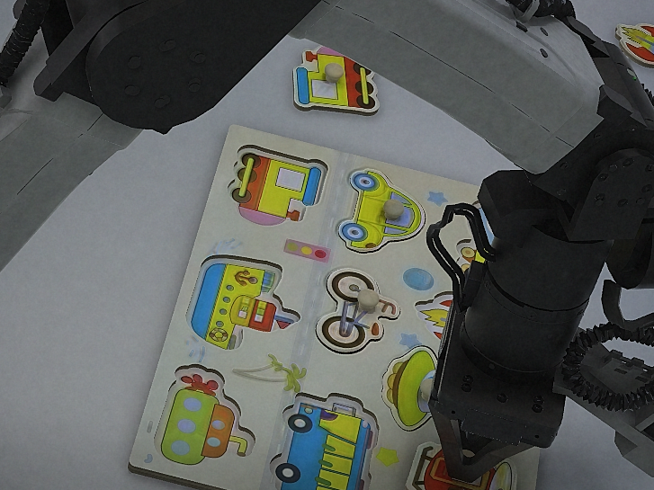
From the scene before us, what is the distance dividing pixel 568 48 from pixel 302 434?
1.072 ft

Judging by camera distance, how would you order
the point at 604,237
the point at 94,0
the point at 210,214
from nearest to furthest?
the point at 94,0 < the point at 604,237 < the point at 210,214

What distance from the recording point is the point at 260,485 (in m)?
1.280

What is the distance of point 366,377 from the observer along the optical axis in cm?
135.6

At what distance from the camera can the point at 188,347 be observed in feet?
4.407

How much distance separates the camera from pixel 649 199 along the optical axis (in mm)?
1124

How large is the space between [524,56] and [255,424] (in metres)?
0.341

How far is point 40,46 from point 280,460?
1.219 ft

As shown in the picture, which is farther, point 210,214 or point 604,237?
point 210,214

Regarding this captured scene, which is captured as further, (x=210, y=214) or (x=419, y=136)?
(x=419, y=136)

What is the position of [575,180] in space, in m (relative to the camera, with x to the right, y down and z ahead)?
(0.117, -0.031, 1.110)

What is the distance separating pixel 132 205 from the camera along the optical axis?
4.685 feet

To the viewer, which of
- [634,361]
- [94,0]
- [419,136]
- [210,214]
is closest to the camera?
[94,0]

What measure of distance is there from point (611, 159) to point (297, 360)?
0.314 metres

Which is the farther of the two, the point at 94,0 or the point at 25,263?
the point at 25,263

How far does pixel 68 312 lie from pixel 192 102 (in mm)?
385

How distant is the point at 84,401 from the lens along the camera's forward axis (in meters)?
1.306

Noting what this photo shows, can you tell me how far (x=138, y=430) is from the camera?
4.234ft

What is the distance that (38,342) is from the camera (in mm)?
1331

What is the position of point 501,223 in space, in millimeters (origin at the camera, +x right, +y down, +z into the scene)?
(85, -11, 1147)

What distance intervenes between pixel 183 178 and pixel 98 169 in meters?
0.053

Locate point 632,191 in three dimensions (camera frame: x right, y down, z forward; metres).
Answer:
(0.146, -0.026, 1.117)

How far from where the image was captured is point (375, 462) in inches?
51.55
